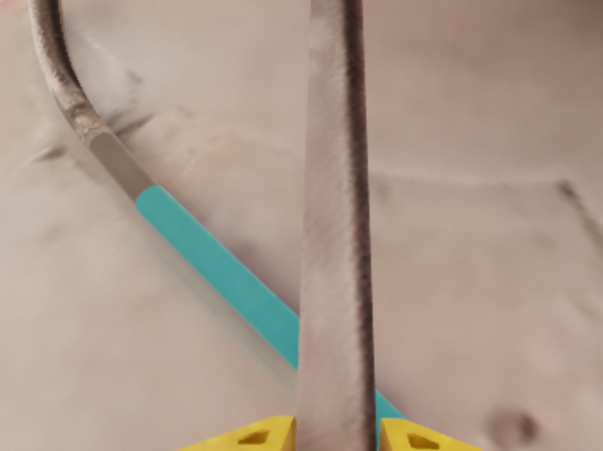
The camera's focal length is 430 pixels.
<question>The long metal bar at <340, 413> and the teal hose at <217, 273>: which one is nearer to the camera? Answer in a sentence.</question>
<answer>For the long metal bar at <340, 413> versus the teal hose at <217, 273>, closer to the camera is the long metal bar.</answer>
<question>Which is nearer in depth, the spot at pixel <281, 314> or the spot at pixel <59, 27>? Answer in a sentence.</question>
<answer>Of the spot at pixel <281, 314> and the spot at pixel <59, 27>, the one in front from the camera's view is the spot at pixel <281, 314>.</answer>
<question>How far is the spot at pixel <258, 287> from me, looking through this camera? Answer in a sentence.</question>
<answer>Along the camera's viewing axis, the spot at pixel <258, 287> is 16.3 centimeters out.</answer>
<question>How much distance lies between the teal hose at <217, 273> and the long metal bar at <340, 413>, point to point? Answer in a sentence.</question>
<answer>As the crow flies, the teal hose at <217, 273> to the long metal bar at <340, 413> is 9.3 centimeters.</answer>
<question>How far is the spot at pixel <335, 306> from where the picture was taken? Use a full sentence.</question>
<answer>The distance from the camera to the spot at pixel <335, 306> comes out to 9.9 centimeters.</answer>
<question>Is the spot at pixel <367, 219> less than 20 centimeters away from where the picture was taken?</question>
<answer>Yes</answer>
